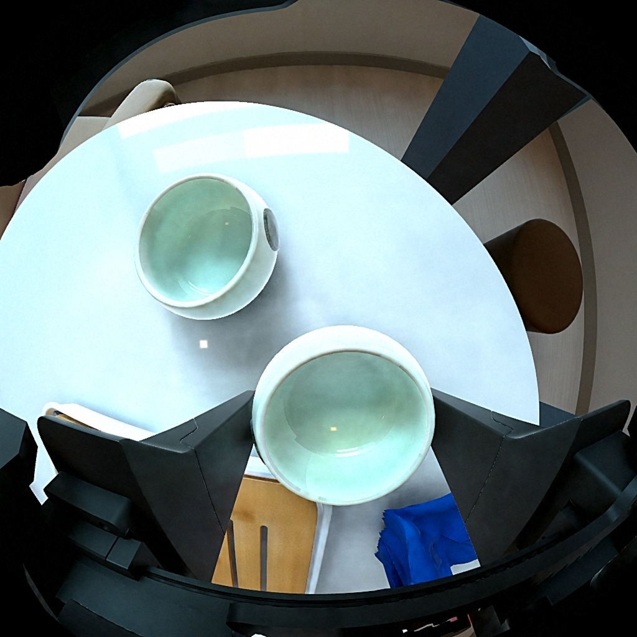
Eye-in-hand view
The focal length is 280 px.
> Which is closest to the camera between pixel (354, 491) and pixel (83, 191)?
Pixel (354, 491)
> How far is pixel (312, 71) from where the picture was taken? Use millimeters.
873 mm
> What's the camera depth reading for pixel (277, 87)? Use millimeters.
874 mm
